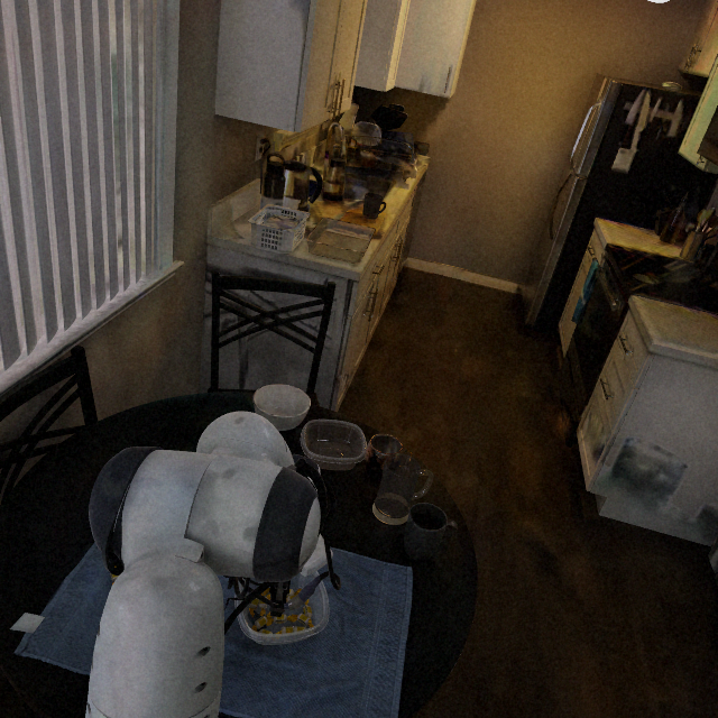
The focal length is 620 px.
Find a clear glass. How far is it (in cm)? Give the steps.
Location: (407, 468)
Opposite edges: (394, 524), (412, 456)
Apparent size = sqrt((412 - 394)^2 + (524 - 456)^2) = 70 px
Real size ≈ 16.9 cm
Distance from the camera = focal length * real size / apparent size = 620 * 16.9 / 70 = 149.7 cm
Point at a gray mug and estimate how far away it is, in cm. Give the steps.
Location: (421, 536)
Opposite edges: (405, 548), (442, 510)
Apparent size = sqrt((442 - 405)^2 + (548 - 510)^2) = 53 px
Real size ≈ 12.1 cm
Distance from the camera = focal length * real size / apparent size = 620 * 12.1 / 53 = 141.5 cm
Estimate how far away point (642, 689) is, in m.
2.082
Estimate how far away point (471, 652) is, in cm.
209.1
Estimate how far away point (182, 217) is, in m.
2.260
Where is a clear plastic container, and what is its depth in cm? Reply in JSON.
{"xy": [322, 606], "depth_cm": 119.9}
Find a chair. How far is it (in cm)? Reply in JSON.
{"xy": [304, 290], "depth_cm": 234.8}
